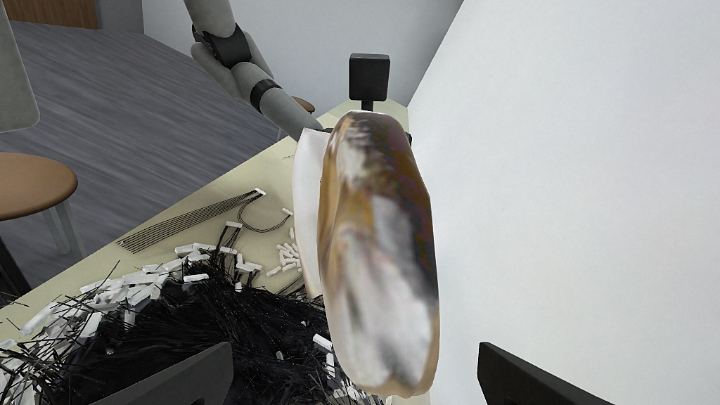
From the viewpoint of this photo, point (113, 342) is 0.211 m away.
Along the camera's viewing axis, point (14, 163) is 0.694 m out.
In camera coordinates, point (20, 387) has a depth of 0.175 m.
The z-distance from the camera to point (96, 242) is 1.038 m.
